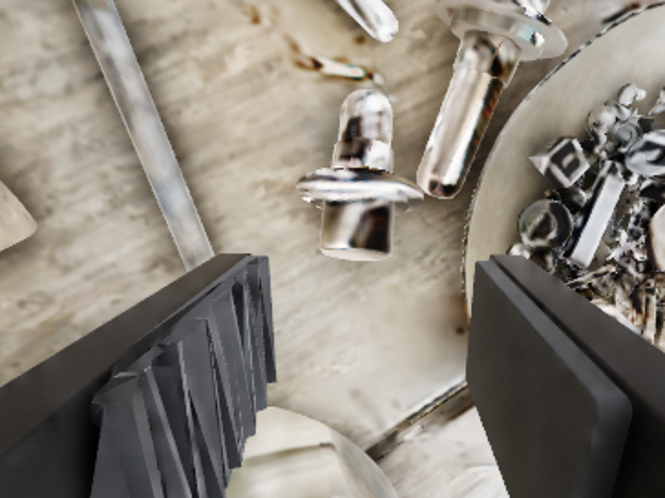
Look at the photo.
<question>Is it the case that the spot at (559, 340) is closer to the camera than the shiny flanged cylinder @ (340, 188)?</question>
<answer>Yes</answer>
<question>Is it the case that the spot at (585, 101) is closer to the camera than the headlight bulb @ (490, 50)?</question>
<answer>No</answer>
<question>Is it the case that the spot at (331, 446) is closer to the camera than the spot at (362, 186)?</question>
<answer>No</answer>
<question>Quick one: depth of the metal rod @ (192, 250) (cm)?</question>
<answer>12.3</answer>
<question>Depth reading at the spot at (132, 68) (cm)?</question>
<answer>11.6</answer>
<question>Tell me the distance between the headlight bulb @ (490, 50) and the metal rod @ (192, 250). Give it in cm.</question>
<answer>10.6</answer>
<question>How far back from the lens is the spot at (448, 106) (cm)?</question>
<answer>12.5</answer>
<question>How far does the camera sit from the spot at (300, 475) (cm)?</question>
<answer>11.0</answer>
